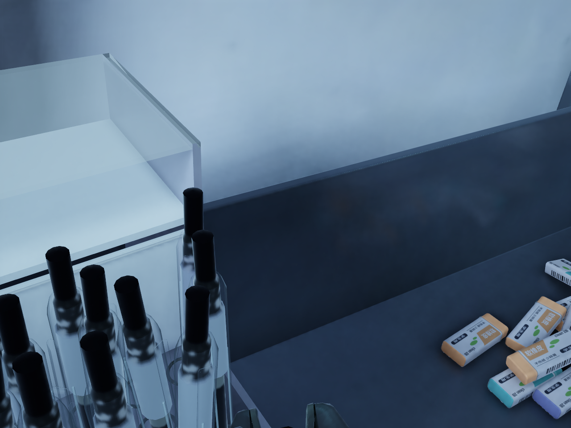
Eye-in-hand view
- Quick one: depth of the surface at (51, 262)?
- ~0.139 metres
- What is the Euclidean distance between the surface at (29, 426) and the surface at (51, 262)?
- ~0.037 metres
- Camera-wise, the surface at (529, 332) or the surface at (179, 162), which is closer?
- the surface at (179, 162)
- How much distance separates the camera from the surface at (56, 232)?
- ~0.205 metres
